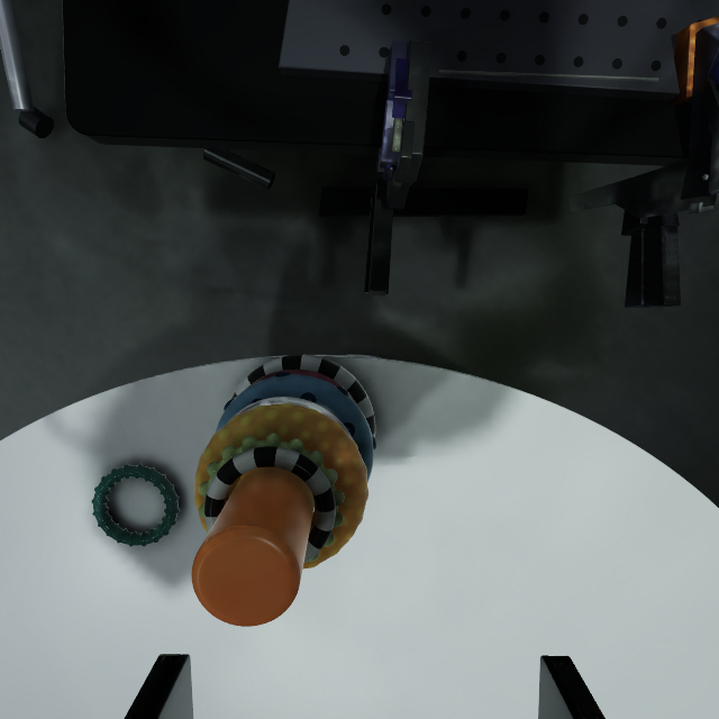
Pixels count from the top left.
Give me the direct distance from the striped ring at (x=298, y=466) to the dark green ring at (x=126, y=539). 21.9 cm
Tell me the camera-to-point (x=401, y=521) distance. The camera is 37.5 cm from point (x=401, y=521).
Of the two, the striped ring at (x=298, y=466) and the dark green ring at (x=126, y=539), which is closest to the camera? It's the striped ring.
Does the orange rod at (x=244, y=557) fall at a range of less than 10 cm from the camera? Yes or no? no
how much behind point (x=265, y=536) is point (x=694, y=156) I'd say 14.7 cm.
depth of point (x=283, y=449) I'd estimate 22.3 cm.
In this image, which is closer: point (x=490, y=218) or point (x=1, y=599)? Point (x=1, y=599), I think.
